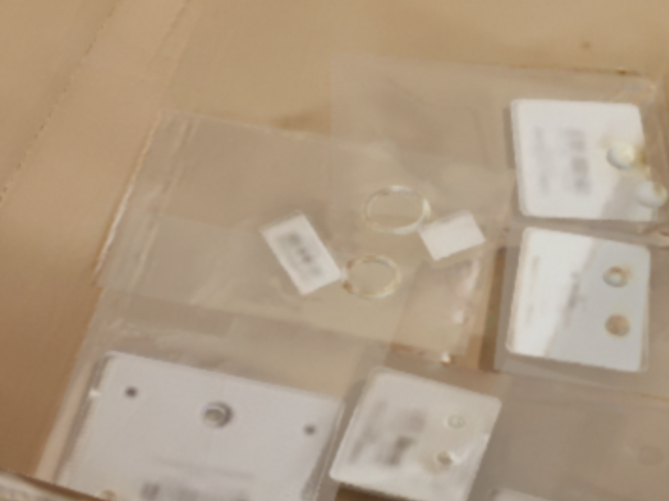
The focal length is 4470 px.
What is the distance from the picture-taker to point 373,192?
1.026m

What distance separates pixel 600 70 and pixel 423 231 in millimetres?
78

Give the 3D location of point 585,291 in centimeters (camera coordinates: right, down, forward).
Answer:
(5.7, 0.9, 100.9)

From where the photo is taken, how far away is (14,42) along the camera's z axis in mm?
1059

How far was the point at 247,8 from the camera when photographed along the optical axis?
1079mm

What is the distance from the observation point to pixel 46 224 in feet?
3.355

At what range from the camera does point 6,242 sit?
1018mm

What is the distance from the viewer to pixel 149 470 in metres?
0.967

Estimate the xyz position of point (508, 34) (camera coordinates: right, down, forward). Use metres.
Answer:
(0.042, -0.052, 1.076)

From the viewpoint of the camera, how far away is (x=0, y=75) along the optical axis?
1.051 m

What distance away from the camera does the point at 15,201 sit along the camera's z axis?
102.7 centimetres

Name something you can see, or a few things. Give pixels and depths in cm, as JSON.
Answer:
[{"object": "small packet", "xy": [408, 417], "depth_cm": 97.8}]
